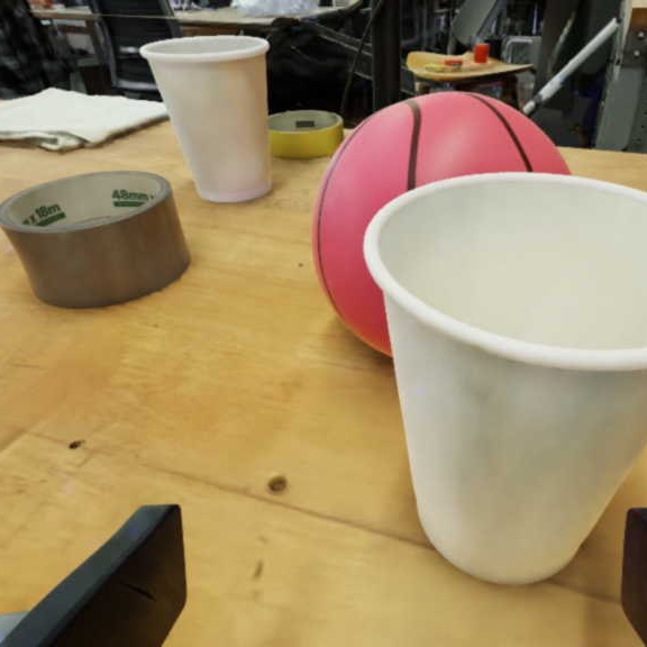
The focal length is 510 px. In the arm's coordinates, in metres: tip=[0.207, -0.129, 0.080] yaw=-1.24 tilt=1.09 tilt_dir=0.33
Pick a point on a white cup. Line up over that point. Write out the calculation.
White cup: at (608, 309)
Where the gripper would land: (404, 642)
Error right in the picture ≈ 0.065 m
Error up in the picture ≈ 0.067 m
Picture right, in the arm's axes = (cos(yaw), sin(yaw)) = (cos(-1.24), sin(-1.24)) = (0.325, -0.946)
Picture up, in the arm's axes = (-sin(yaw), cos(yaw)) = (0.946, 0.325)
Move = error right × picture right + error up × picture up = 0.065 × (0.325, -0.946) + 0.067 × (0.946, 0.325) = (0.085, -0.040) m
New position = tip + move = (0.207, -0.129) + (0.085, -0.040) = (0.292, -0.169) m
Length of the move = √(0.085² + (-0.040)²) = 0.094 m
Lined up before moving (within 0.02 m)? 0.094 ≥ 0.02, so no
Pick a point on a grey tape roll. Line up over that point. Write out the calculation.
Grey tape roll: at (142, 244)
Where the gripper would land: (404, 642)
Error right in the picture ≈ -0.146 m
Error up in the picture ≈ 0.192 m
Picture right, in the arm's axes = (cos(yaw), sin(yaw)) = (cos(-1.24), sin(-1.24)) = (0.325, -0.946)
Picture up, in the arm's axes = (-sin(yaw), cos(yaw)) = (0.946, 0.325)
Move = error right × picture right + error up × picture up = -0.146 × (0.325, -0.946) + 0.192 × (0.946, 0.325) = (0.134, 0.201) m
New position = tip + move = (0.207, -0.129) + (0.134, 0.201) = (0.341, 0.072) m
Length of the move = √(0.134² + 0.201²) = 0.242 m
Lined up before moving (within 0.02 m)? 0.242 ≥ 0.02, so no
